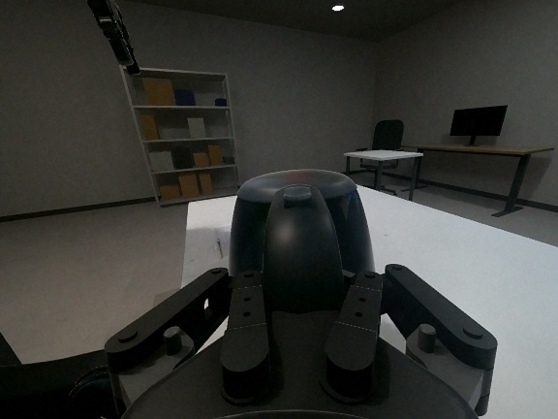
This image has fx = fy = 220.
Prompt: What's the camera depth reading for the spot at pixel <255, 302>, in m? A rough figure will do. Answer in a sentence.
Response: Measured from the camera, the spot at pixel <255, 302> is 0.08 m away.

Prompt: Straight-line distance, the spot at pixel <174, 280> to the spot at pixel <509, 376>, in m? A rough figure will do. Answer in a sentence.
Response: The estimated distance from the spot at pixel <509, 376> to the spot at pixel <174, 280> is 1.83 m.

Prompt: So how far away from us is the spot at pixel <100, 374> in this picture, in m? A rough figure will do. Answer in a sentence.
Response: Looking through the camera, the spot at pixel <100, 374> is about 0.45 m away.

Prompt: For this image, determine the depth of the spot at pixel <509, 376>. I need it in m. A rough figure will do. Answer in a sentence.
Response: Along the camera's viewing axis, the spot at pixel <509, 376> is 0.21 m out.

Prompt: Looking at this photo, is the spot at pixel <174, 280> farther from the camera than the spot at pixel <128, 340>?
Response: yes

